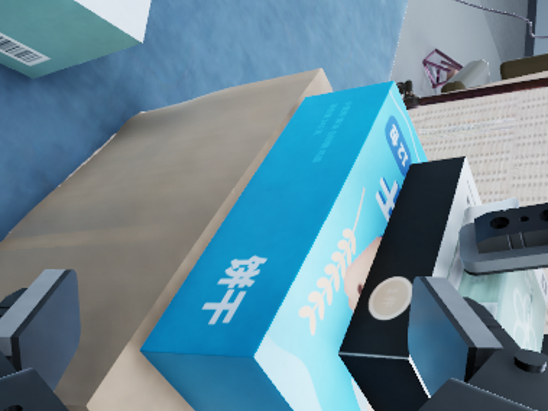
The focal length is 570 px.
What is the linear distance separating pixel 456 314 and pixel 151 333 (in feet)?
0.368

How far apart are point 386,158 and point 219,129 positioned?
0.099m

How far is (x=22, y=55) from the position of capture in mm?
307

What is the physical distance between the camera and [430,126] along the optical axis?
1.575 metres

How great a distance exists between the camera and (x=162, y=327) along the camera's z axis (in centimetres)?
19.8

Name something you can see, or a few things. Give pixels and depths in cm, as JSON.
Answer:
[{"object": "blue cookie box", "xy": [321, 223], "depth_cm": 20.7}]

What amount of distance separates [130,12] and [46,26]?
0.042m

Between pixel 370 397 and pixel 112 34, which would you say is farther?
pixel 112 34

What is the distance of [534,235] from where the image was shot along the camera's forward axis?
0.658 ft

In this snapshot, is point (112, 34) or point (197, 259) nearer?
point (197, 259)

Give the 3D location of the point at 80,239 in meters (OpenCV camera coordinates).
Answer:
(-0.094, 0.017, 0.273)

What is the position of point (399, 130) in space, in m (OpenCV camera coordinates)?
(0.058, -0.035, 0.272)

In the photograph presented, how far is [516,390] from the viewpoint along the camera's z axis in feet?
0.316

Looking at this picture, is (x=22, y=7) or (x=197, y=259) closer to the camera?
(x=197, y=259)

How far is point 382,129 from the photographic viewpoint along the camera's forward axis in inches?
10.06

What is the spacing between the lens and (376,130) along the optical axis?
250 mm

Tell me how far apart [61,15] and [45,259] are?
11.7 cm

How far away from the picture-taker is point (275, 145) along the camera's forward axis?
0.887 ft
